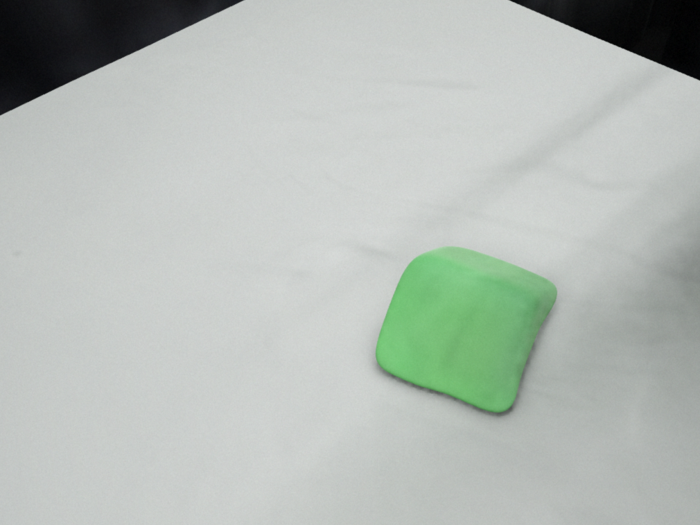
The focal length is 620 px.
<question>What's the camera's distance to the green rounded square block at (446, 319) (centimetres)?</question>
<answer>Roughly 33.5 centimeters from the viewpoint.</answer>
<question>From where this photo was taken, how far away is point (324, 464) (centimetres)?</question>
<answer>Somewhere near 33.0 centimeters.</answer>
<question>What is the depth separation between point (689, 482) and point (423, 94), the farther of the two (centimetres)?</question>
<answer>22.1 centimeters behind.</answer>
